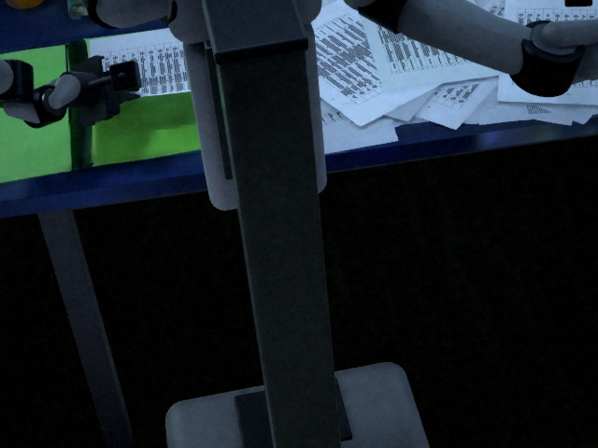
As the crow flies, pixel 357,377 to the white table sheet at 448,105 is 0.59 metres.
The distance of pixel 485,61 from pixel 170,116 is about 0.68 metres.
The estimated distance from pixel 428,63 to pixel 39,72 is 0.70 metres.
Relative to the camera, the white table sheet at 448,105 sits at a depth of 2.11 metres.
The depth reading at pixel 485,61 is 1.65 metres.
